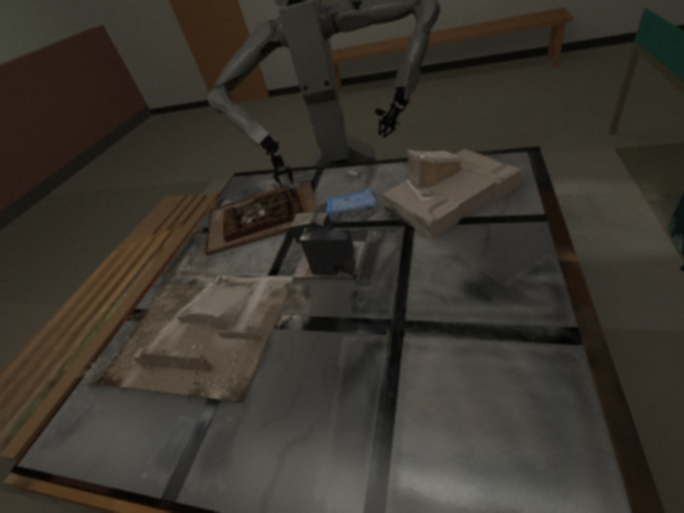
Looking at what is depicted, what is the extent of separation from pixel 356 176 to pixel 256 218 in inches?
24.47

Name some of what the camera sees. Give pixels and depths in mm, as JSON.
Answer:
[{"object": "brown architectural model", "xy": [284, 210], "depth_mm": 1983}, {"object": "beige rectangular slab", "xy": [205, 353], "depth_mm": 1426}, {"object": "beige architectural model", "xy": [449, 195], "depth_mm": 1695}, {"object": "building model", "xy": [316, 234], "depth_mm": 1490}, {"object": "light blue towel", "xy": [366, 198], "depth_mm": 1932}]

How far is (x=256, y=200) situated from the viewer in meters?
2.13

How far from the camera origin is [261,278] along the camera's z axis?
5.495 ft

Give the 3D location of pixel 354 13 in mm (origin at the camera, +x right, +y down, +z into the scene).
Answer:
(65, -1228, 1867)

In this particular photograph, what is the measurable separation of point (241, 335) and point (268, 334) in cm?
10.2

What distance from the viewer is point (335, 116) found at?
7.238ft

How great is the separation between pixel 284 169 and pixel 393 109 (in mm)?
670

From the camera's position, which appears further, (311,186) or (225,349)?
(311,186)

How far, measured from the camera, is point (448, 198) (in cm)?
168.3

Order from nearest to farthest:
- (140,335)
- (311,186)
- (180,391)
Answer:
(180,391) < (140,335) < (311,186)

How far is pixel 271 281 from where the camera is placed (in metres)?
1.65

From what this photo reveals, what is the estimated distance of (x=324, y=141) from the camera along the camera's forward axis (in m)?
2.32

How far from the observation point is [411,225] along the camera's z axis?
1730 mm

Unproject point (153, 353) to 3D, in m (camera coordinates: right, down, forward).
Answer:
(-0.696, 0.357, 1.361)

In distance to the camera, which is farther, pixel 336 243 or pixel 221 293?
pixel 221 293

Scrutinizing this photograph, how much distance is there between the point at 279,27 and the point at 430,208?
1.24 meters

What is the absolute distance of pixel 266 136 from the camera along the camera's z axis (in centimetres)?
191.0
